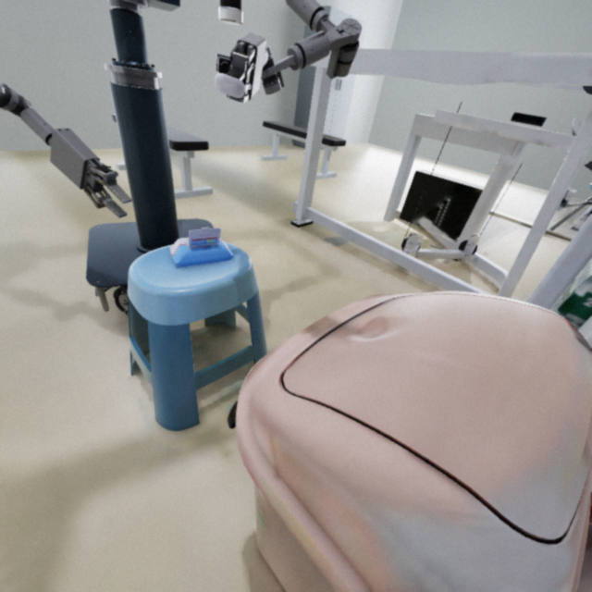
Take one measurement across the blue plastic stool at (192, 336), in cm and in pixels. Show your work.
Actual span ≈ 41.7 cm
Edge pixels: (128, 340), (265, 333)
Span in pixels = √((265 − 128)² + (340 − 333)²) = 137 px
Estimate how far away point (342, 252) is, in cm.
200.8
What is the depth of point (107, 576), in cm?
61.8
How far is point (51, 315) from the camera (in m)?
1.19
